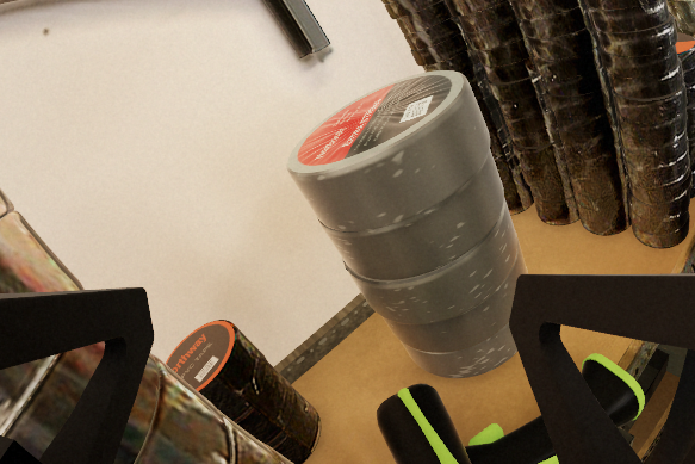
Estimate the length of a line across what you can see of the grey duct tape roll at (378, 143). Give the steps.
Real size ≈ 13.5 cm
Opposite edges: (304, 197), (480, 109)
Size in the image = √((480 - 304)² + (197 - 109)²) = 197 px
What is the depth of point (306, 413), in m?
0.391
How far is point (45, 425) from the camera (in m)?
0.106
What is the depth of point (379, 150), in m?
0.228
